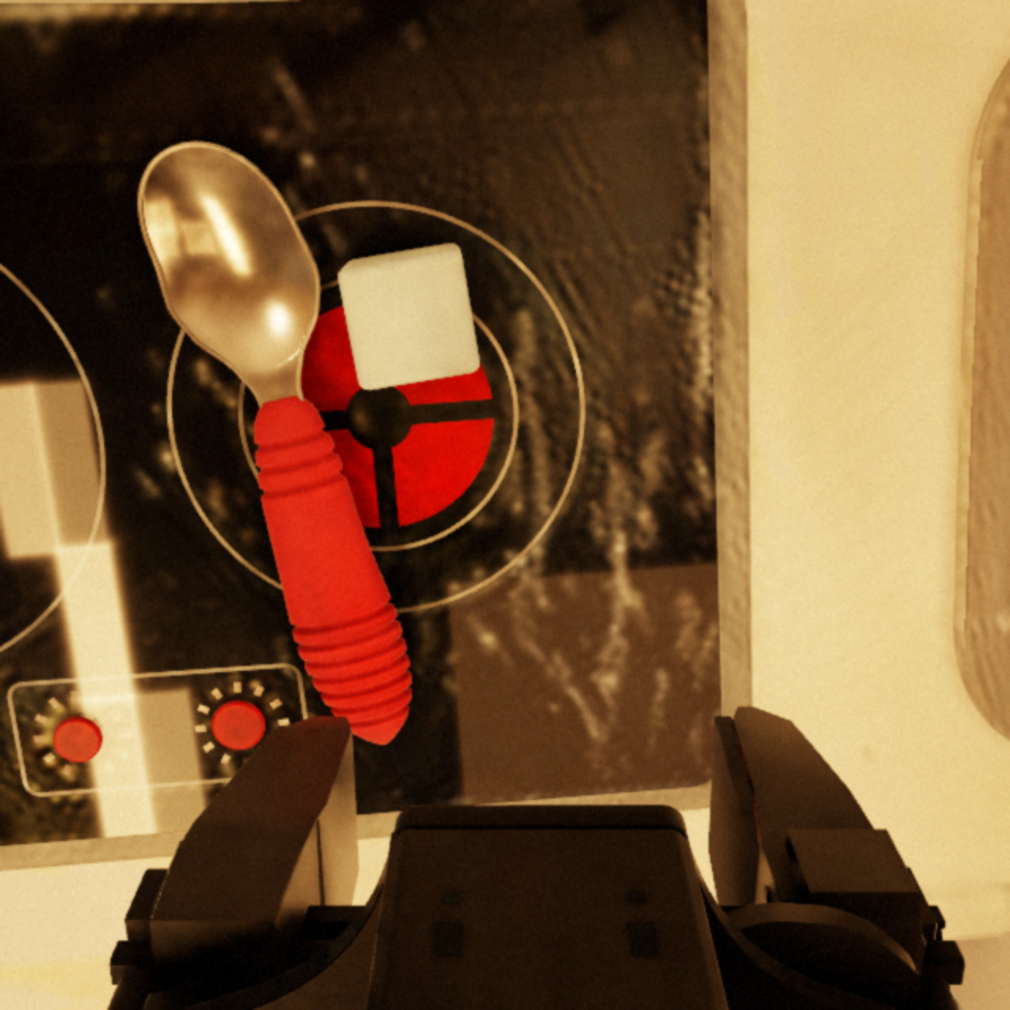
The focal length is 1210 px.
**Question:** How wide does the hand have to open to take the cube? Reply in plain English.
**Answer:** Something like 24 mm.

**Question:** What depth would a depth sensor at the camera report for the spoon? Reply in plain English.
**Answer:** Estimated at 254 mm.

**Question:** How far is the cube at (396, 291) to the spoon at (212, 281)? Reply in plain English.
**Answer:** Best guess: 46 mm.

